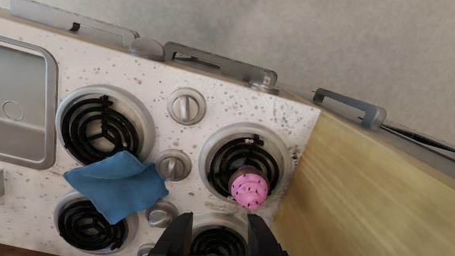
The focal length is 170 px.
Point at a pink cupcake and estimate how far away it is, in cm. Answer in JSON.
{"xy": [252, 185], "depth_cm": 19.7}
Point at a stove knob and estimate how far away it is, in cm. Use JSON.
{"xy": [170, 168], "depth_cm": 24.1}
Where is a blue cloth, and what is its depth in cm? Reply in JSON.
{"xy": [111, 177], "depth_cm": 23.4}
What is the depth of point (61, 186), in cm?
27.4
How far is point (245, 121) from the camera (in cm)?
24.4
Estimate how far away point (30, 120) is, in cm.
31.7
